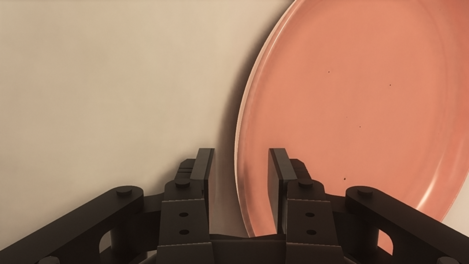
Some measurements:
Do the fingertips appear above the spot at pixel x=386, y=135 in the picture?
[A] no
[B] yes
A
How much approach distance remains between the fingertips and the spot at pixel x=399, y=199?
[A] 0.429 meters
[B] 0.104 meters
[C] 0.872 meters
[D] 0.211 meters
B
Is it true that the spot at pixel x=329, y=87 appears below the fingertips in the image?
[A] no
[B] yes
A
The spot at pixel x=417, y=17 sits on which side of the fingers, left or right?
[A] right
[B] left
A
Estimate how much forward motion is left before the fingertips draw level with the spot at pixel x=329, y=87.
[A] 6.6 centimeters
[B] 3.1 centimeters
A
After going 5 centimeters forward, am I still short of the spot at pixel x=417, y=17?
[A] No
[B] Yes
B
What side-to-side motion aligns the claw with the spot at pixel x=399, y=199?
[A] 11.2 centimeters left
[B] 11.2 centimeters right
B
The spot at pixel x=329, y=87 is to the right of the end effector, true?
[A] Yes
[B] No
A
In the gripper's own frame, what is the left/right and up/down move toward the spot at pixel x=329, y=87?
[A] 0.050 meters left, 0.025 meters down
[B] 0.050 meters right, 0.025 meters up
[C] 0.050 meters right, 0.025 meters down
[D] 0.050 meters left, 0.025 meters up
B
